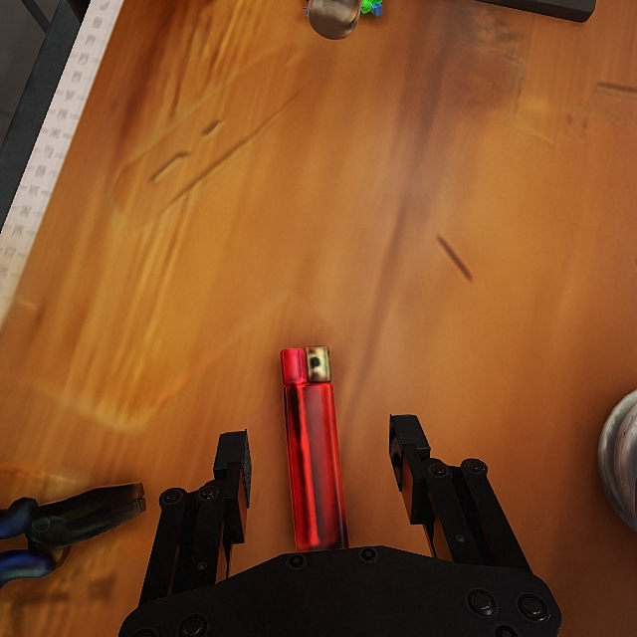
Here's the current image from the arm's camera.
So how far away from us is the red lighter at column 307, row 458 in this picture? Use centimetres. 20.7 cm
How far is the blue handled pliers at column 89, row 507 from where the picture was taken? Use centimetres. 20.3 cm
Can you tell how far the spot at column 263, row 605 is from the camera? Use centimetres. 11.0 cm
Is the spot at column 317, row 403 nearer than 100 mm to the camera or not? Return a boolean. false
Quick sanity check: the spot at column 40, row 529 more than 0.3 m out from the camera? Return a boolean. false
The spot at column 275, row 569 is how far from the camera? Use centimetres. 11.7 cm
